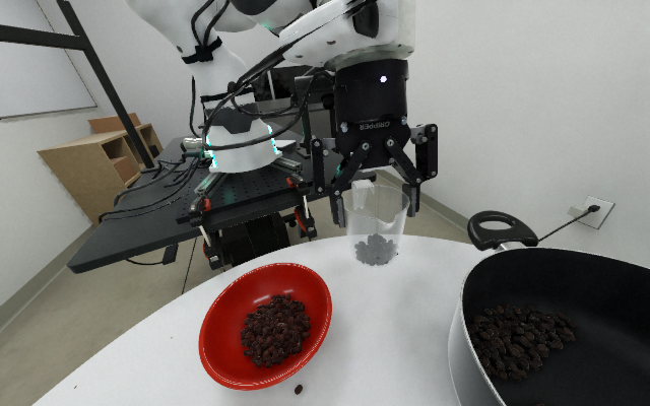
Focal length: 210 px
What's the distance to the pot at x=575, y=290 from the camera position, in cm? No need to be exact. 26
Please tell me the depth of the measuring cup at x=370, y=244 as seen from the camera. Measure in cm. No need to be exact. 25
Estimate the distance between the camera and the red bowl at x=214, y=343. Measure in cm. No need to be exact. 26
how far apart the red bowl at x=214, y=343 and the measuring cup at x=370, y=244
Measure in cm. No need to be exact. 22
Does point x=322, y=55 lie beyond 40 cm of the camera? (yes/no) No.
